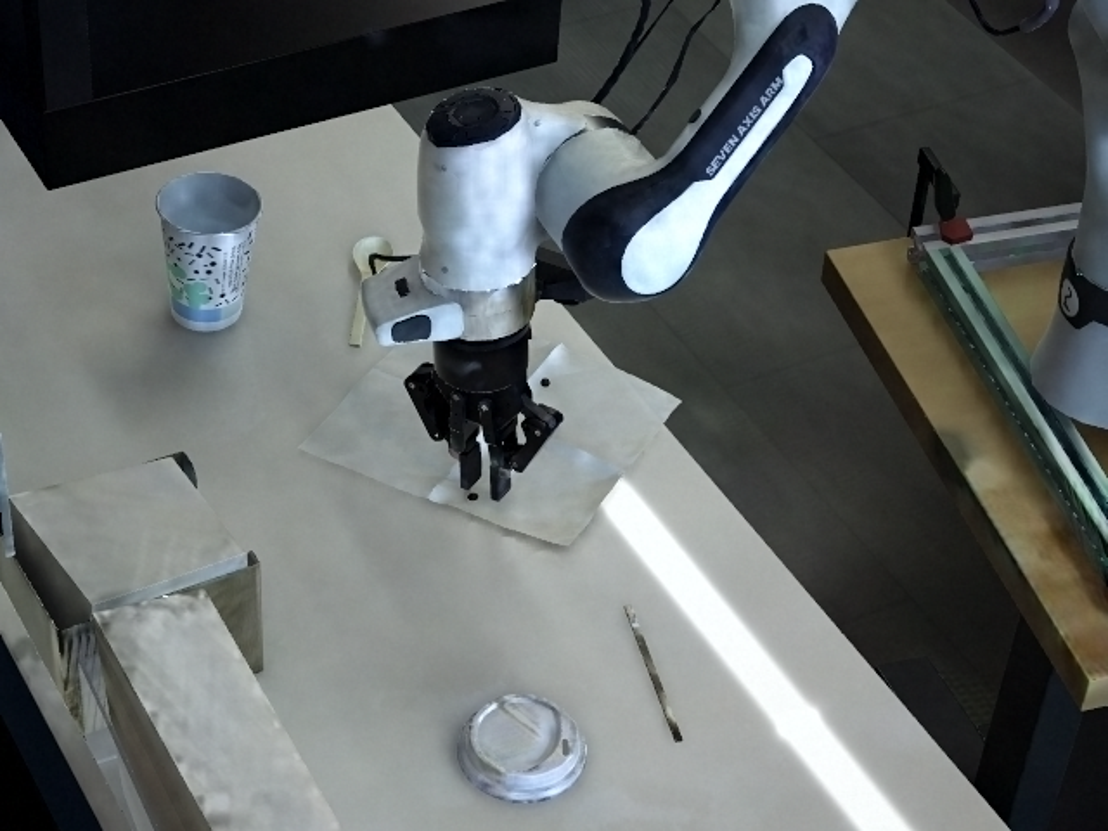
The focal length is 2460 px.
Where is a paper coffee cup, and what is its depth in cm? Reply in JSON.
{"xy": [210, 291], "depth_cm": 211.3}
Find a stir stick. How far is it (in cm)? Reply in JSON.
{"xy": [677, 738], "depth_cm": 182.8}
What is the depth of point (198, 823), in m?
1.522
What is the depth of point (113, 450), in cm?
202.7
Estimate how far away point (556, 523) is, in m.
1.990
